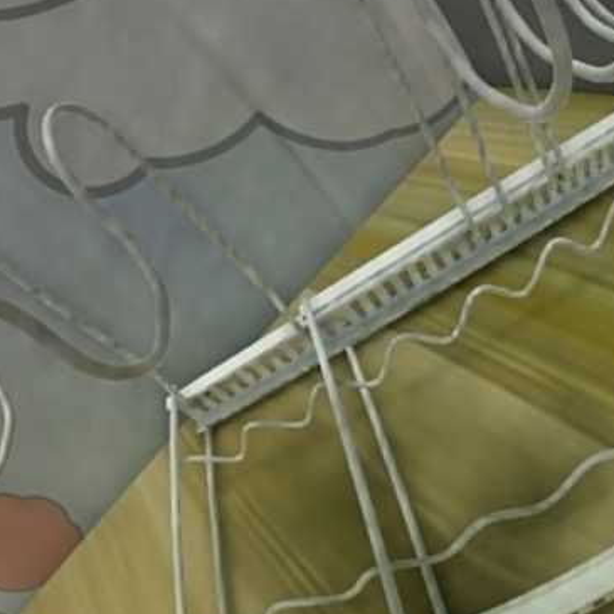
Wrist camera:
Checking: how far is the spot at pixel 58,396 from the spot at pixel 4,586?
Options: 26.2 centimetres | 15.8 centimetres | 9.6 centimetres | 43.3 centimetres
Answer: 15.8 centimetres
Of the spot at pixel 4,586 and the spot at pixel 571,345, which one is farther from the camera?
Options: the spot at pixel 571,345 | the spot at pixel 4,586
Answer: the spot at pixel 4,586
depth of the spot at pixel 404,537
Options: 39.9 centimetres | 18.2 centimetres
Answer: 18.2 centimetres
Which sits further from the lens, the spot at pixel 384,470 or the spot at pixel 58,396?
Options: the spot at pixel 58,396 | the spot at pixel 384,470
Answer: the spot at pixel 58,396
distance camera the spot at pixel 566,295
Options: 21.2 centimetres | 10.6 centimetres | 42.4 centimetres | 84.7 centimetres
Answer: 21.2 centimetres
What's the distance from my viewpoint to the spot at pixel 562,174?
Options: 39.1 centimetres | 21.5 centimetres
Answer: 21.5 centimetres
